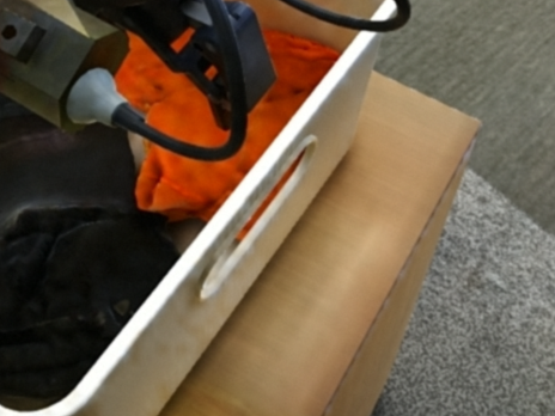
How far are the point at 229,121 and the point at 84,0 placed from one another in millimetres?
123

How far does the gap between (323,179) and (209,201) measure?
0.246 feet

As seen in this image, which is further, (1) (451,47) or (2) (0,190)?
(1) (451,47)

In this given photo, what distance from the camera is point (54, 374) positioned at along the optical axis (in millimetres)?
421

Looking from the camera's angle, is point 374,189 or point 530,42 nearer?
point 374,189

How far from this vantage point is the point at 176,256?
48.3 centimetres

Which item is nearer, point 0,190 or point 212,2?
point 212,2

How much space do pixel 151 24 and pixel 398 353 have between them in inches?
34.18

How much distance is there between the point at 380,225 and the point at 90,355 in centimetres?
19.9

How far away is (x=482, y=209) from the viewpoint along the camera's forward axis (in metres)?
1.282

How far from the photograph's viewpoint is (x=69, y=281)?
445mm

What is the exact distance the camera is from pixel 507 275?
1.223 m

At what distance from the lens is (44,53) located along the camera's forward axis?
283 mm

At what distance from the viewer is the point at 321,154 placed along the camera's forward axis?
0.451 metres

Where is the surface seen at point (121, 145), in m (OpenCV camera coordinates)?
(-0.103, -0.042, 0.528)

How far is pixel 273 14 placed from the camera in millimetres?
494

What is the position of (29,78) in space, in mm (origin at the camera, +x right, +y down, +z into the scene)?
(-88, -46, 283)
